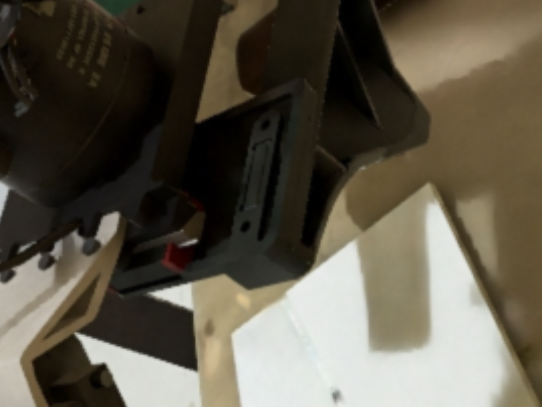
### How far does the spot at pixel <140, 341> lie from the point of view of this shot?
82.8cm.

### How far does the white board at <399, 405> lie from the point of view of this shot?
34.0cm.

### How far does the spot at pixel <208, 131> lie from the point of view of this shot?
26.1cm.

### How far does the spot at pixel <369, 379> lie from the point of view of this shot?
35.3cm.

